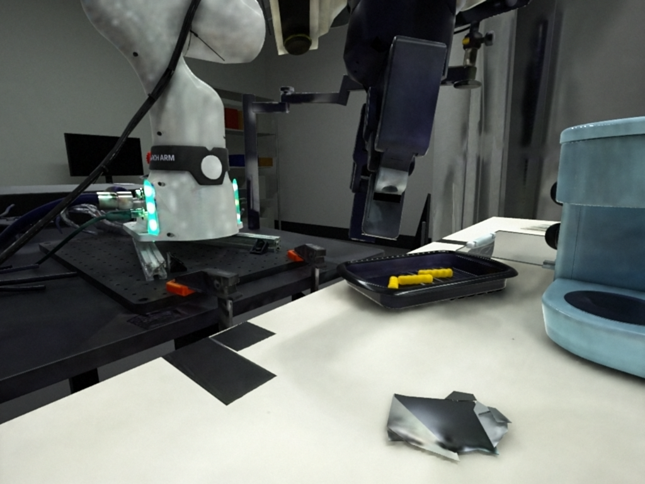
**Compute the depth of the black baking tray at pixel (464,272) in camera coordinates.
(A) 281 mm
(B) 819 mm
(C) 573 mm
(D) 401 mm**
C

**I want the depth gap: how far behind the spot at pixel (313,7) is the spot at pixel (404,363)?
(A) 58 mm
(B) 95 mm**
A

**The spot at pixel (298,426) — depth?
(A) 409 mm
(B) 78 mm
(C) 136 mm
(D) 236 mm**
D

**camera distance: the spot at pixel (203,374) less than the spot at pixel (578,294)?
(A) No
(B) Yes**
B

